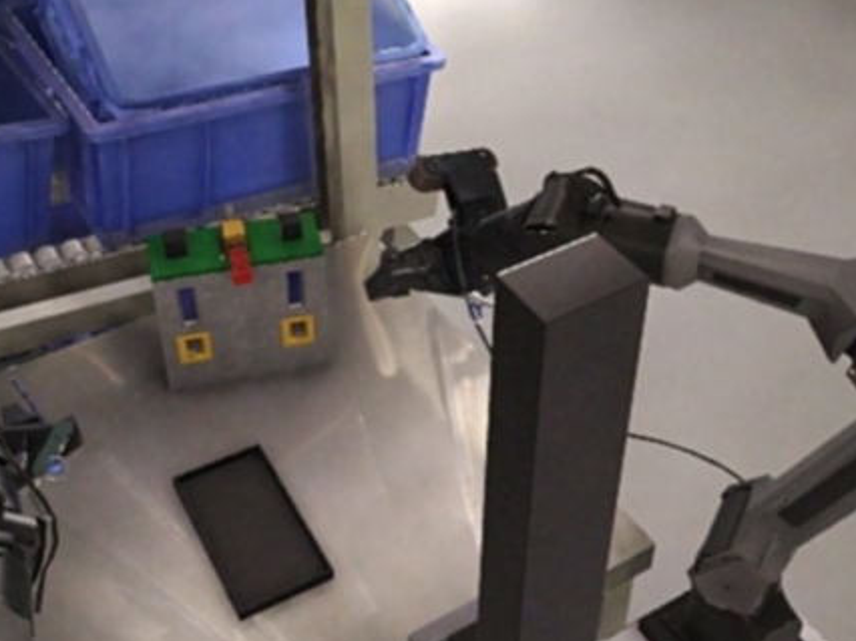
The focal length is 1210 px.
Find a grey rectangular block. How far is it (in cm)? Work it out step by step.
Location: (276, 330)
Opposite edges: (161, 338), (327, 313)
Size in pixels = √((327 - 161)² + (338 - 313)²) = 168 px
True size ≈ 17.1 cm
Distance from the camera = focal length × true size / size in pixels = 1210 × 17.1 / 168 = 123.2 cm
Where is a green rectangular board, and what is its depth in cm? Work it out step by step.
Location: (199, 244)
Opposite edges: (148, 258), (220, 246)
Size in pixels = √((220 - 148)² + (258 - 246)²) = 73 px
True size ≈ 7.2 cm
Distance from the camera = focal length × true size / size in pixels = 1210 × 7.2 / 73 = 119.3 cm
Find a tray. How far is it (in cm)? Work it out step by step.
Location: (278, 537)
Opposite edges: (205, 552), (296, 506)
Size in pixels = √((296 - 205)² + (552 - 506)²) = 102 px
True size ≈ 9.5 cm
Distance from the camera = focal length × true size / size in pixels = 1210 × 9.5 / 102 = 112.7 cm
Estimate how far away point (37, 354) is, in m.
2.080
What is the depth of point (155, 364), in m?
1.316
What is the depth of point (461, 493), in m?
1.173
